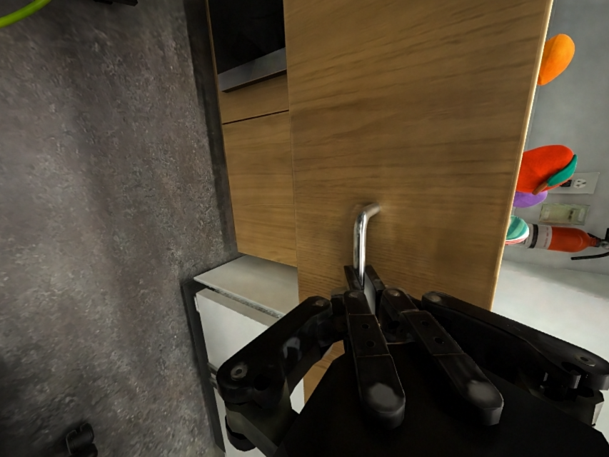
please estimate depth for the red plush fruit at <546, 174>
Use inches. Format: JSON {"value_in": 13}
What's the depth to point <267, 88>, in inches? Format: JSON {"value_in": 25}
Is point <76, 446> in front of point <198, 46>, as seen from the camera? Format: JSON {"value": true}
Distance of the fire extinguisher at <564, 238> from the lens, in inches? Format: JSON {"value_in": 28}
